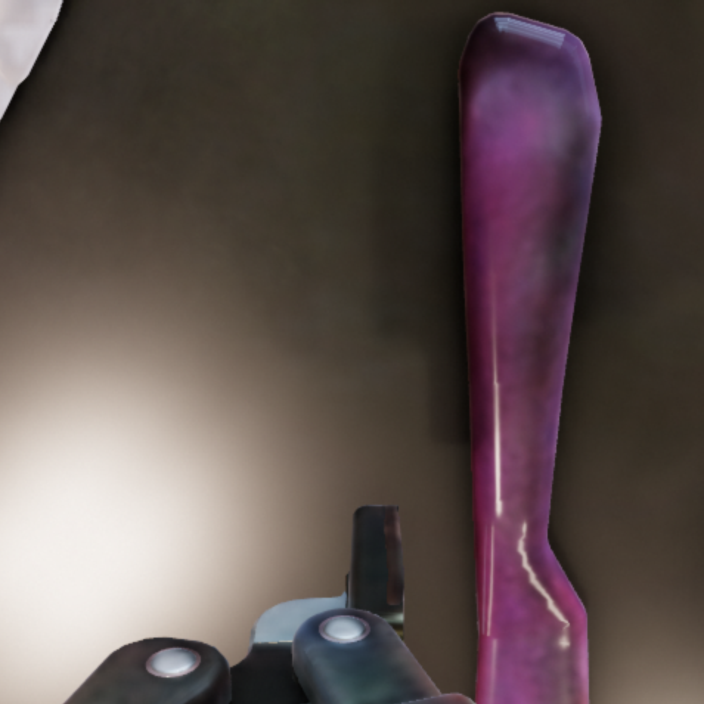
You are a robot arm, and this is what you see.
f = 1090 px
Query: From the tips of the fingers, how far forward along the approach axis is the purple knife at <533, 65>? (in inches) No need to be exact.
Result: 1in
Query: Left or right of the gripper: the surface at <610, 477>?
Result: right
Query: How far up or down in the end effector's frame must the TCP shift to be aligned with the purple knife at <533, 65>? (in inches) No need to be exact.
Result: 3in up
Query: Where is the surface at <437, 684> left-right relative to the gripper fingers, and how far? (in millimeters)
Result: 16mm to the left
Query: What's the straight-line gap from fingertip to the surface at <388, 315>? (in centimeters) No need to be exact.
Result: 5cm
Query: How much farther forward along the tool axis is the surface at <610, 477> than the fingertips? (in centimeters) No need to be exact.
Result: 3cm
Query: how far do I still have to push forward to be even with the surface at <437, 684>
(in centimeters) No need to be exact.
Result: 3cm
